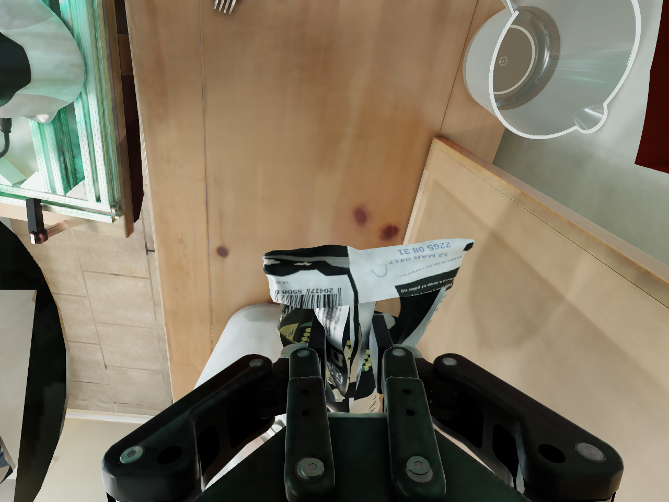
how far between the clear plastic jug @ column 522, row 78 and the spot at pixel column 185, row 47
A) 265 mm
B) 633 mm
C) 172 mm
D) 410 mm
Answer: D) 410 mm
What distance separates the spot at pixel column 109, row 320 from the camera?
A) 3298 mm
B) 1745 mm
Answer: B) 1745 mm
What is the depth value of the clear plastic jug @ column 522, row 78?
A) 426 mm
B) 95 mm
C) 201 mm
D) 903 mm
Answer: A) 426 mm
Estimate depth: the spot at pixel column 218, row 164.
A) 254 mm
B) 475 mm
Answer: B) 475 mm
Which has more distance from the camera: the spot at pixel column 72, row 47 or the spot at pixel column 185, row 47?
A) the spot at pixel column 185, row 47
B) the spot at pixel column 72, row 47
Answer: B) the spot at pixel column 72, row 47
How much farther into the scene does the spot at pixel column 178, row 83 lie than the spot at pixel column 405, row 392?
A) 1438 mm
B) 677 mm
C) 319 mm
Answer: C) 319 mm
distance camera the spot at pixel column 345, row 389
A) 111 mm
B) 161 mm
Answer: B) 161 mm
